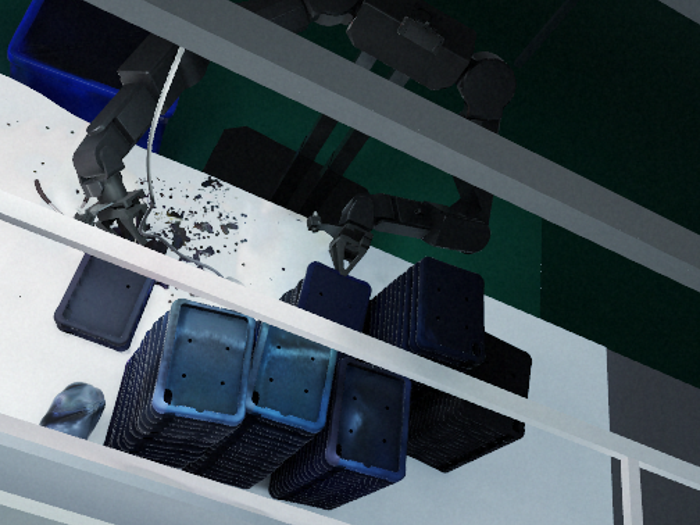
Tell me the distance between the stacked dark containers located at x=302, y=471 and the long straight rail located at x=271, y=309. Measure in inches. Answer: 14
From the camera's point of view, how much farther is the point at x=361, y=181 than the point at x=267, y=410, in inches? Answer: 70
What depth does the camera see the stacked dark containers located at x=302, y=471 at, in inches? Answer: 51
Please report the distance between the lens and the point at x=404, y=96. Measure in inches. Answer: 33
